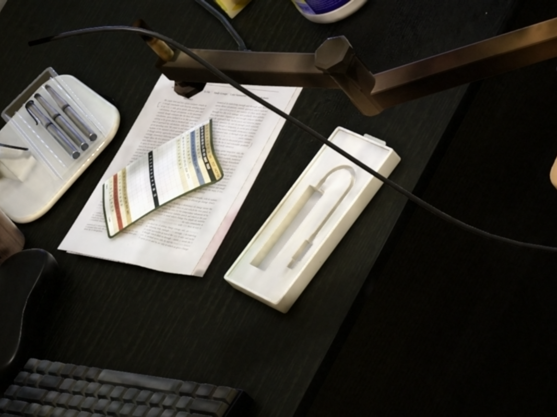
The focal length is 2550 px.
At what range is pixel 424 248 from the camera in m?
3.63

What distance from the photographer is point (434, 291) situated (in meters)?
3.57

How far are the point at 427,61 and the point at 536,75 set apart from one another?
1.72m

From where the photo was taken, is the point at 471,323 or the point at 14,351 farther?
the point at 471,323

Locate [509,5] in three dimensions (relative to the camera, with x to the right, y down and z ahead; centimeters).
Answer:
(24.5, -21.5, 270.5)

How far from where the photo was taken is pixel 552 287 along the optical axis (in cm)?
345.3

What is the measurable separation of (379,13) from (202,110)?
0.23 metres

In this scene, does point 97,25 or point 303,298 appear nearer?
point 303,298

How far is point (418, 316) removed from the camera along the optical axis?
11.681 ft

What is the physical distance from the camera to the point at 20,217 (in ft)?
9.66

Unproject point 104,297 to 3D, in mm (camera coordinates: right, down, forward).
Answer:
(-190, 98, 2794)

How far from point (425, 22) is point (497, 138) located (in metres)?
0.93

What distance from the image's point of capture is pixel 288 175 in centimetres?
274.2

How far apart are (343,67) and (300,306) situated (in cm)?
63.9

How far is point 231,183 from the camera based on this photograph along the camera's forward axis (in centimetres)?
278.4

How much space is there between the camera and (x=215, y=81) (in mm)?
2127

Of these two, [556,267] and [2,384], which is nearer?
[2,384]

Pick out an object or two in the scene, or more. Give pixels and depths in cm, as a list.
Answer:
- white box (285, 245): 265.8 cm
- striped scorecard (137, 193): 284.7 cm
- gray pen (63, 105): 298.8 cm
